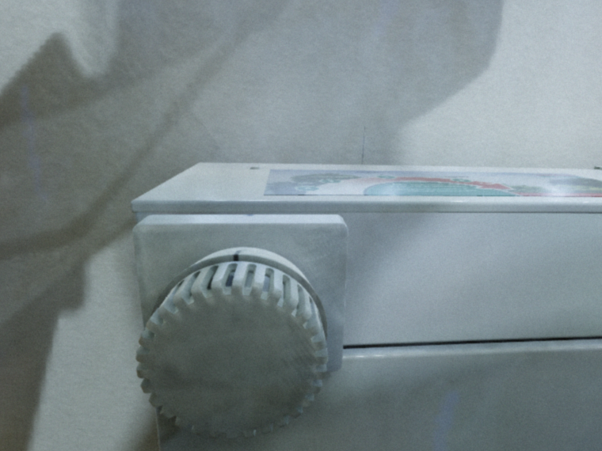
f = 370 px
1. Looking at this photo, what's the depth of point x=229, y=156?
26.2 cm
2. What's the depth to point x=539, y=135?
26.9 cm
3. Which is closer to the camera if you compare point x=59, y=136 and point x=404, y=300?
point x=404, y=300
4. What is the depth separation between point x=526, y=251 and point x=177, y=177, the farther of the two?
4.0 cm
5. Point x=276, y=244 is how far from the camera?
14.2 cm
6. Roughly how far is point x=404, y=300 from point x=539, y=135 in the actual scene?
19.9 cm
